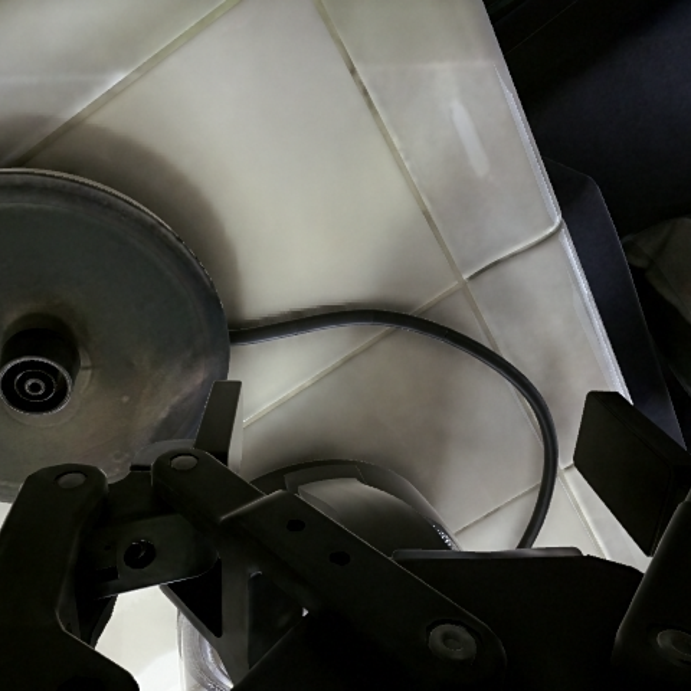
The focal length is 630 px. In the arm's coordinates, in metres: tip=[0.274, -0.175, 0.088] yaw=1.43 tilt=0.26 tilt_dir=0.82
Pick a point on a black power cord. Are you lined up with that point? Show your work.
Black power cord: at (452, 334)
Where the gripper would land: (305, 244)
Error right in the picture ~ 0.070 m
Error up in the picture ~ -0.044 m
Picture right, in the arm's axes = (cos(yaw), sin(yaw)) = (cos(1.43), sin(1.43)) = (0.140, 0.990)
Picture up, in the arm's axes = (-sin(yaw), cos(yaw)) = (-0.990, 0.140)
Move = error right * picture right + error up * picture up = 0.070 * (0.140, 0.990) + (-0.044) * (-0.990, 0.140) = (0.053, 0.063) m
Goal = tip + move = (0.274, -0.175) + (0.053, 0.063) = (0.327, -0.112) m
Length of the move = sqrt(0.053**2 + 0.063**2) = 0.082 m
Lined up (within 0.02 m)? 0.082 >= 0.02, so no
